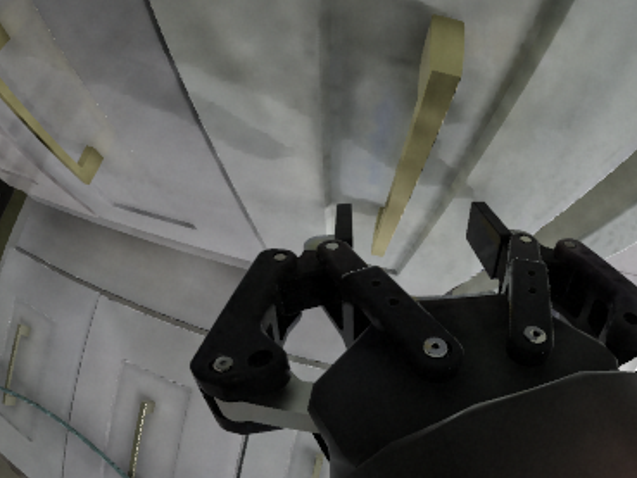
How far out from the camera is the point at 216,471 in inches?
14.73

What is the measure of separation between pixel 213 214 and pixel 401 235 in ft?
0.506

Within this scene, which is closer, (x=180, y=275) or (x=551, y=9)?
(x=551, y=9)

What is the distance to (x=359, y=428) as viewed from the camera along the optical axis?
6.3 cm

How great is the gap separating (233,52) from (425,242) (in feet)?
0.564

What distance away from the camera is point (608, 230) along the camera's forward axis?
0.450ft

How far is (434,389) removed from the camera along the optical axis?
6.9cm

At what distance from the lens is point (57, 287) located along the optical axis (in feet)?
1.533

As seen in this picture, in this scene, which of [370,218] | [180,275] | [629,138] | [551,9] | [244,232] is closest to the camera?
[551,9]

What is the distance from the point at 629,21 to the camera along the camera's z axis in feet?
0.169

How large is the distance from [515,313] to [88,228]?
63.6 cm

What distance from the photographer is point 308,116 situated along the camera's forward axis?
0.135 meters

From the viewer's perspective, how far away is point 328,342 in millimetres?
454

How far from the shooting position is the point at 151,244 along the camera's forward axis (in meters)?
0.511

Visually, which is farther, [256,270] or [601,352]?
[256,270]

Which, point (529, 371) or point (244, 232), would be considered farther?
point (244, 232)

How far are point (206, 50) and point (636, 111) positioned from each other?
0.506 ft

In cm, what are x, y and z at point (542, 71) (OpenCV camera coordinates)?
(6.6, -4.9, 8.0)

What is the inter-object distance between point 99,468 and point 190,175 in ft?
1.558

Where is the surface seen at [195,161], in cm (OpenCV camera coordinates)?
(-7.5, -4.6, 20.0)

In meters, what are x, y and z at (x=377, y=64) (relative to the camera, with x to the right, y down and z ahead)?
(0.019, -0.058, 0.105)

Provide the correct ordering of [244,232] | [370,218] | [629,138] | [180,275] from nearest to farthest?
[629,138], [370,218], [244,232], [180,275]

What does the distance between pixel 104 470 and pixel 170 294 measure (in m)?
0.300
